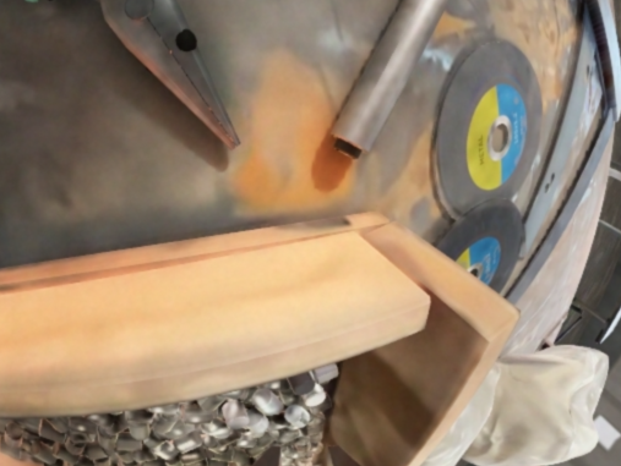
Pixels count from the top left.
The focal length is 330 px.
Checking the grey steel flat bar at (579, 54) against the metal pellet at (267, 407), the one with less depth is the metal pellet.
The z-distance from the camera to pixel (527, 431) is 8.1 in.
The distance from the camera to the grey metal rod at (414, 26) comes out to 3.5 in.
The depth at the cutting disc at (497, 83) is 5.1 in.
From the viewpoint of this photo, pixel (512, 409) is 9.0 in away.
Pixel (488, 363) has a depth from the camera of 3.1 in.
